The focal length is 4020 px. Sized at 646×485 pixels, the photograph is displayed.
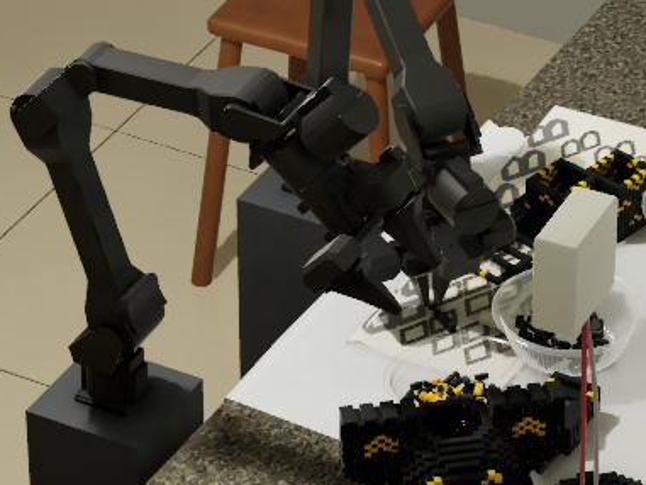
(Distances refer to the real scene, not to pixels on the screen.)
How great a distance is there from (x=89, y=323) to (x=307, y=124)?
412 millimetres

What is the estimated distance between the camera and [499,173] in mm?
4717

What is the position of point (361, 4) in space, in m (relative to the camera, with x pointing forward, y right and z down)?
(5.626, 0.055, -0.333)

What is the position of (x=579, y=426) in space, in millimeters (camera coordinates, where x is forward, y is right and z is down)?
(4280, 272, 196)

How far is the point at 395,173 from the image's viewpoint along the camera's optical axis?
4.02 m

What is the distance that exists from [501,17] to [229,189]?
2.049 ft

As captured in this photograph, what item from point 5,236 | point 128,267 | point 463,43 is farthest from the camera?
point 463,43

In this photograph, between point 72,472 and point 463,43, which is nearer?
point 72,472

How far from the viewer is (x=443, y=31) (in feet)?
18.80

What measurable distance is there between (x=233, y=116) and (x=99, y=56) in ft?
0.58

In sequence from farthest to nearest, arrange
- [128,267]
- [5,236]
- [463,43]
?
[463,43]
[5,236]
[128,267]

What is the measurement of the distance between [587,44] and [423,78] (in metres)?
0.66

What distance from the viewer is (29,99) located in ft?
13.67

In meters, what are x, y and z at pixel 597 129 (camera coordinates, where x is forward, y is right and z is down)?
(4.794, 0.328, -0.134)

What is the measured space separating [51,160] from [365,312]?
1.536 ft

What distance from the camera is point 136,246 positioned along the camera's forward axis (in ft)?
19.43

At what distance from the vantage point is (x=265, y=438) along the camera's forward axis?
431.0 cm

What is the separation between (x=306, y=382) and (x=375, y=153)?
1.24 metres

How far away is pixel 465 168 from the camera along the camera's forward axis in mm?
4320

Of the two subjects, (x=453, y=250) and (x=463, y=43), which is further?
(x=463, y=43)

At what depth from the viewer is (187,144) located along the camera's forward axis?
6143mm

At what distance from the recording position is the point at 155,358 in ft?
18.69

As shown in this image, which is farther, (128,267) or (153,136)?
(153,136)
